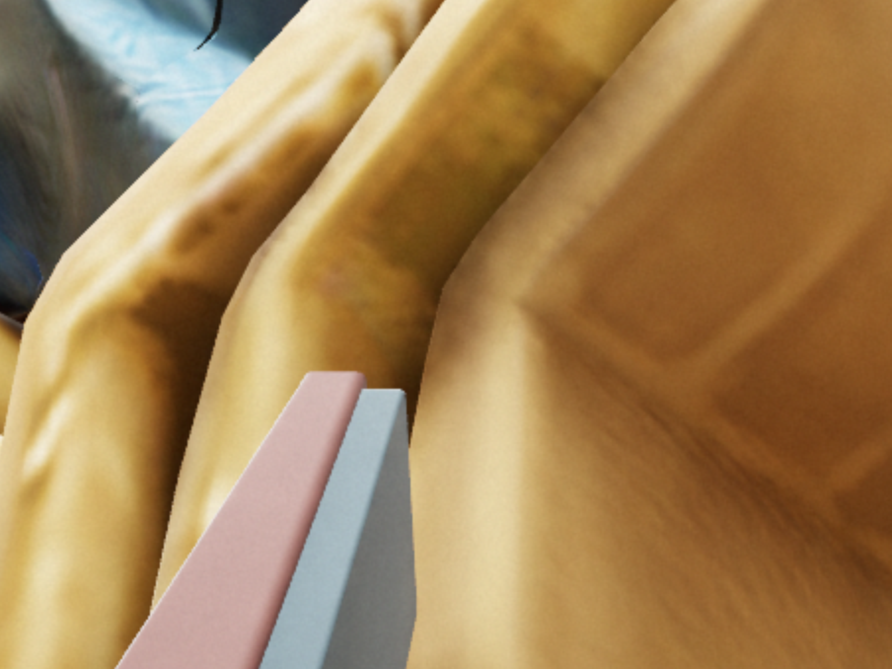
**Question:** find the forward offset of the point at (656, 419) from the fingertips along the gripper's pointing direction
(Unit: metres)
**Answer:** About 0.038 metres along the axis.

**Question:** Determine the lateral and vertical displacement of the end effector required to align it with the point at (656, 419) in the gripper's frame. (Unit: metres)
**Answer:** Move the gripper 0.001 metres right and 0.012 metres down.

